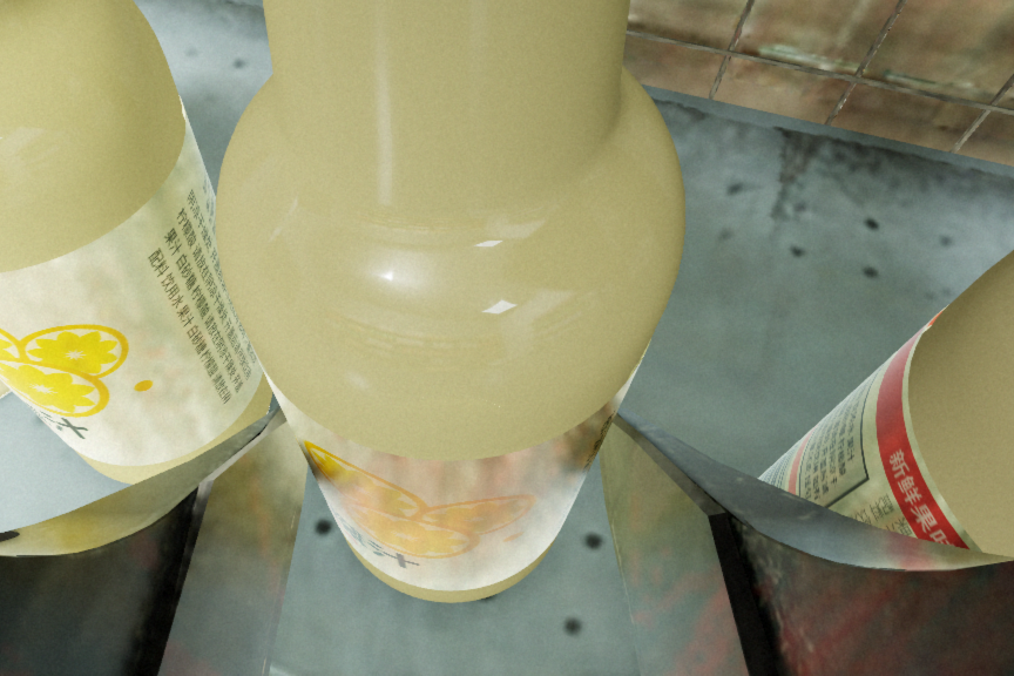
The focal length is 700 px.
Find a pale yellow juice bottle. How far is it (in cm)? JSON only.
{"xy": [418, 146], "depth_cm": 6.4}
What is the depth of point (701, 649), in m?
0.089
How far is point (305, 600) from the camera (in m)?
0.195
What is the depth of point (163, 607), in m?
0.083
